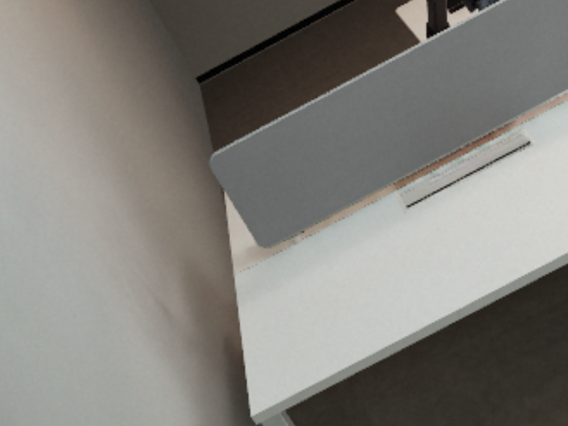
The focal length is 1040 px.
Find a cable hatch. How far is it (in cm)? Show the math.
Position in the image: (422, 188)
Opposite edges: (404, 200), (524, 136)
Span in the image = sqrt((524 - 404)^2 + (200 - 136)^2) = 136 px
Physical span: about 36.7 cm
Distance from the camera = focal length * physical span / span in the image = 1040 * 36.7 / 136 = 280.6 cm
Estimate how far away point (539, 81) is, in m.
2.834
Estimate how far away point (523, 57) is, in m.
2.799
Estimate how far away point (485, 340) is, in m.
3.464
